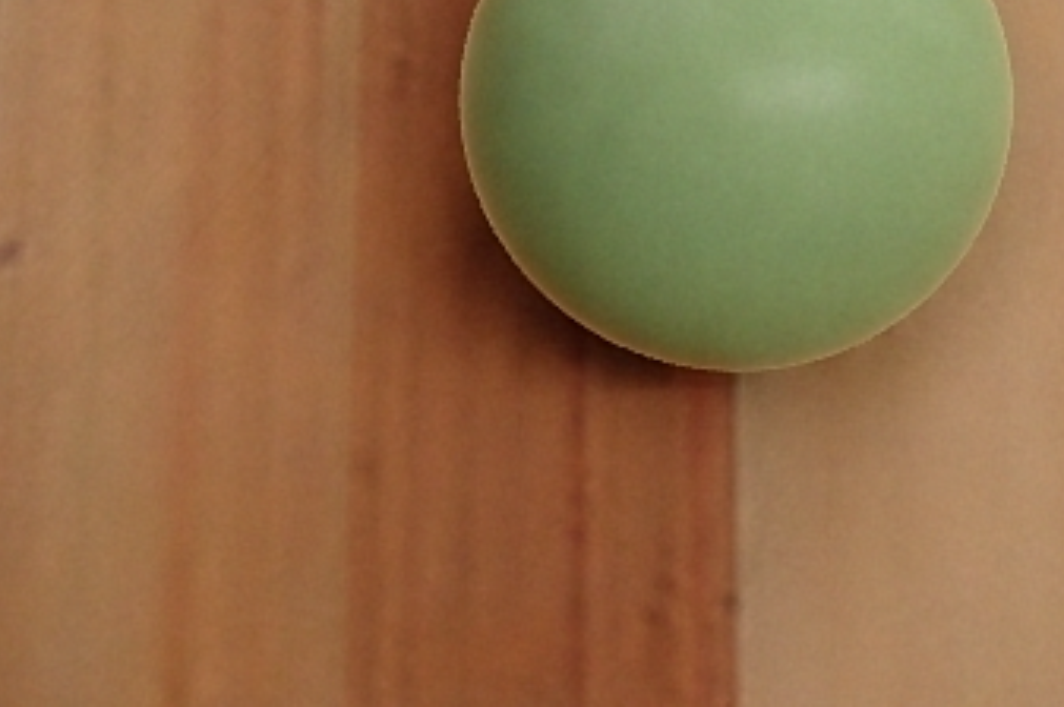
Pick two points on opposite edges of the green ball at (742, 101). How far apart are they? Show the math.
Real size ≈ 4.1 cm
Endpoints: (461, 101), (1012, 101)
Size in the image = 1012 − 461 = 551 px
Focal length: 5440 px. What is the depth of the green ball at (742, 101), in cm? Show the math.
Depth = focal length × real size ÷ size in the image = 5440 × 4.1 ÷ 551 = 40.5 cm
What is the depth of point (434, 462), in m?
0.421
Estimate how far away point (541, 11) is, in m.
0.399
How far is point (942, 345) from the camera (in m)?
0.425
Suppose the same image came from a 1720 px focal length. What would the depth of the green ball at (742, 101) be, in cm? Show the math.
Depth = focal length × real size ÷ size in the image = 1720 × 4.1 ÷ 551 = 12.8 cm
